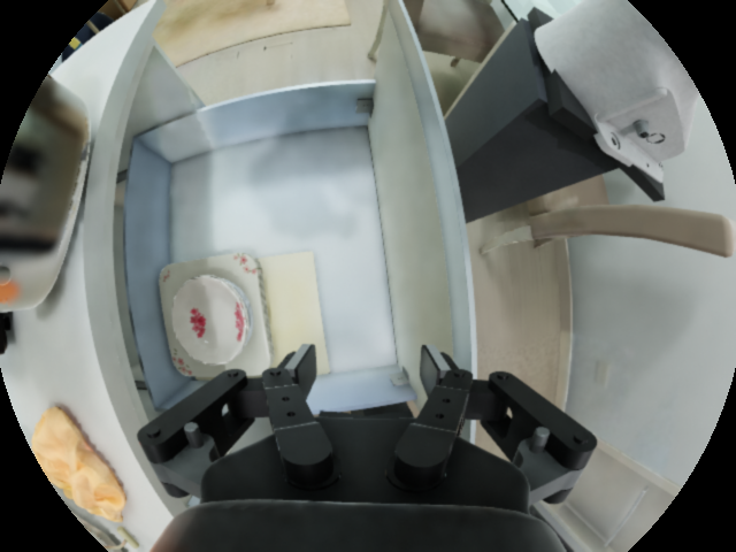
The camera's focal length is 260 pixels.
Which is further into the scene, the dining chair at pixel (604, 219) or the point at (378, 4)? Use a full sentence. Of the dining chair at pixel (604, 219) and the point at (378, 4), the more remote from the camera is the point at (378, 4).
Depth reading at the white bowl at pixel (205, 331)? Use a full sentence. Looking through the camera, the white bowl at pixel (205, 331) is about 43.0 cm away.
what is distance of the point at (240, 328) to the camera
Use a full sentence. The point at (240, 328) has a depth from the camera of 42.7 cm.
